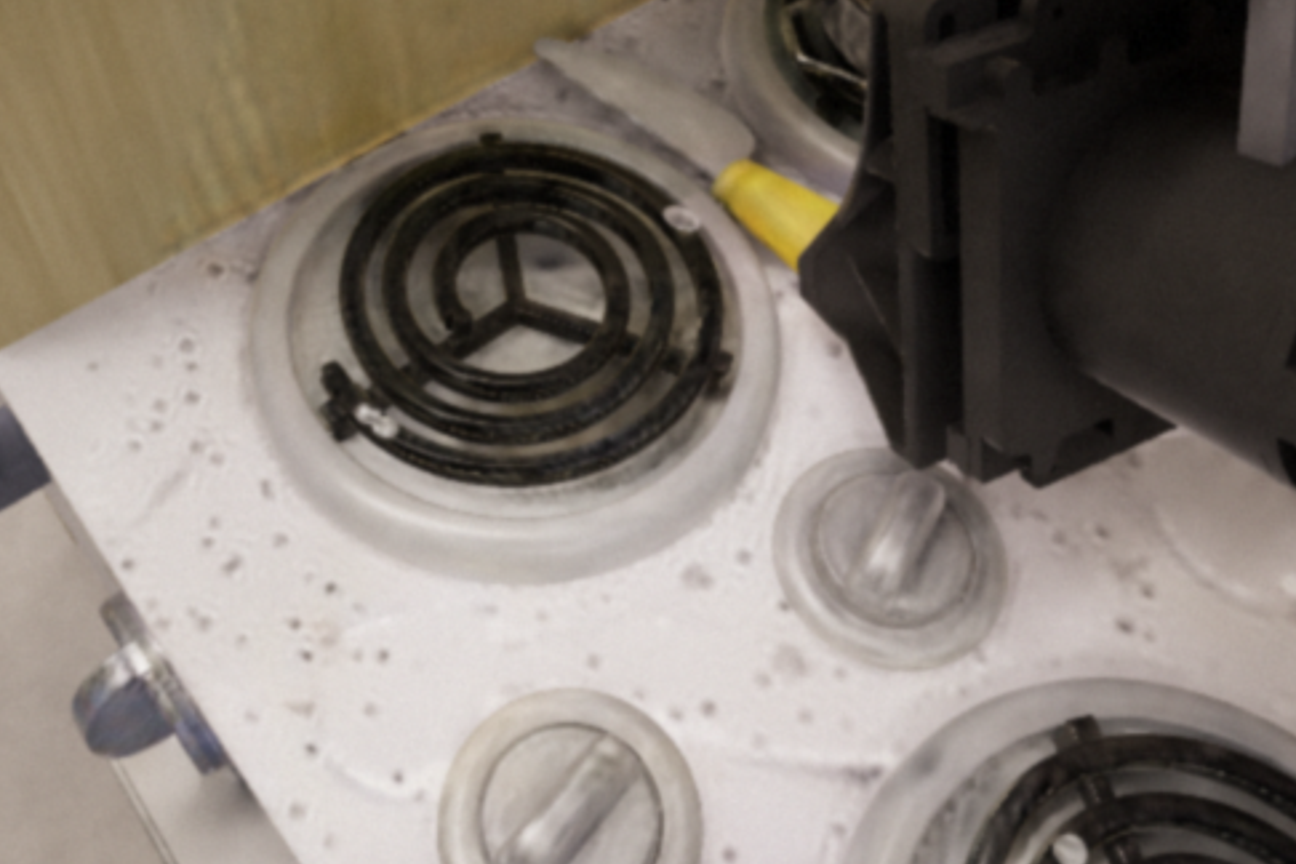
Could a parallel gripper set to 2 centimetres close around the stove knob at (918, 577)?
No
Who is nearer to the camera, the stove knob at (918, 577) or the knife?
That would be the stove knob.
